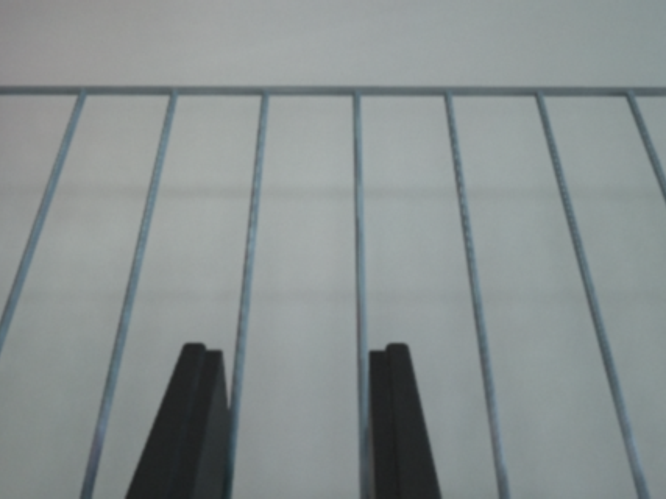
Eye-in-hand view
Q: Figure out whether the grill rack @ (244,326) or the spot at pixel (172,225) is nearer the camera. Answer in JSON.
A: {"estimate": "grill rack @ (244,326)"}
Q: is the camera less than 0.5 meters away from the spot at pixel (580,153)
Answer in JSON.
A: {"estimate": true}
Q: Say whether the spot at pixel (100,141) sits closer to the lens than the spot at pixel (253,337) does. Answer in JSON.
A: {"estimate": false}
